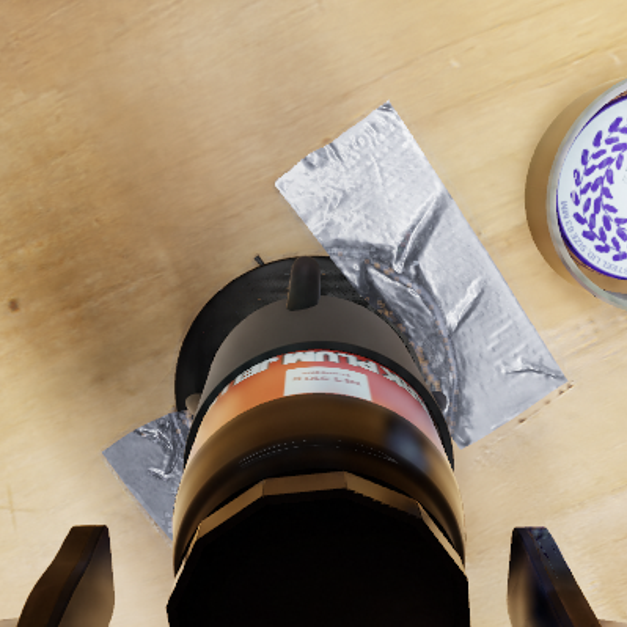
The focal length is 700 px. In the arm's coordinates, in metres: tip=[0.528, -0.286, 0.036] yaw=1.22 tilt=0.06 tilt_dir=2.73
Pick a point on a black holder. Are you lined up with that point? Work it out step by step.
Black holder: at (410, 269)
Spot straight below the gripper: (309, 384)
Gap right in the image ≈ 0.038 m
Gap up in the image ≈ 0.043 m
Image right, in the arm's axes = (cos(yaw), sin(yaw)) = (cos(1.22), sin(1.22)) = (0.344, 0.939)
Image up, in the arm's axes = (-sin(yaw), cos(yaw)) = (-0.939, 0.344)
Move = gap right * image right + gap up * image up = 0.038 * (0.344, 0.939) + 0.043 * (-0.939, 0.344) = (-0.027, 0.050) m
New position = tip + move = (0.528, -0.286) + (-0.027, 0.050) = (0.501, -0.236) m
Length of the move = sqrt((-0.027)^2 + 0.050^2) = 0.057 m
Lined up (within 0.02 m)? 0.057 >= 0.02, so no
